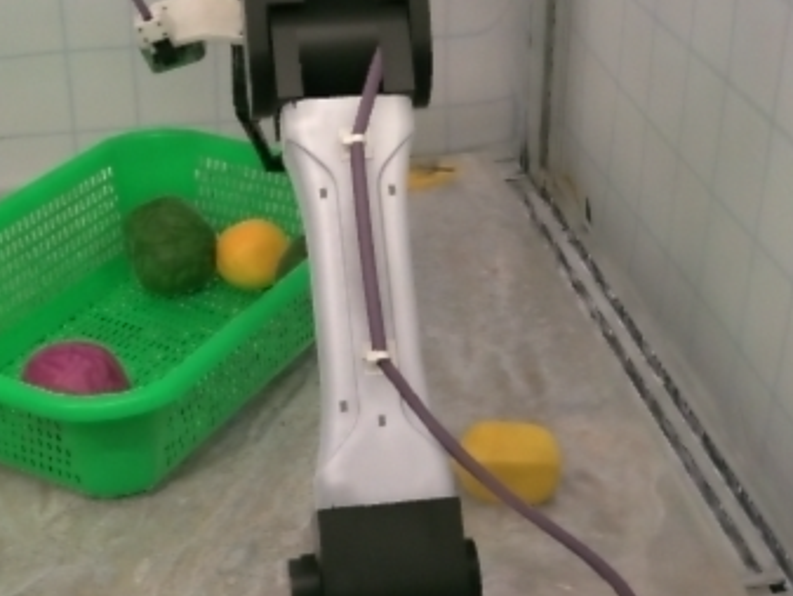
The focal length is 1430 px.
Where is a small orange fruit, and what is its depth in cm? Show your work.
Location: (250, 246)
Edge pixels: (235, 284), (262, 219)
Size in pixels = √((262 - 235)² + (284 - 219)²) = 70 px
True size ≈ 5.6 cm
Depth = focal length · true size / size in pixels = 1430 · 5.6 / 70 = 114.4 cm
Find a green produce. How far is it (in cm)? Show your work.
Location: (175, 224)
Edge pixels: (124, 244), (216, 244)
Size in pixels = 216 - 124 = 92 px
True size ≈ 7.6 cm
Depth = focal length · true size / size in pixels = 1430 · 7.6 / 92 = 118.1 cm
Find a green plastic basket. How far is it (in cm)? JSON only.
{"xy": [135, 453], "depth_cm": 89.3}
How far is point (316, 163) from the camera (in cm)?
67.5
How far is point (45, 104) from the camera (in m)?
1.315
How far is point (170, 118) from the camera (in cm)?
134.6
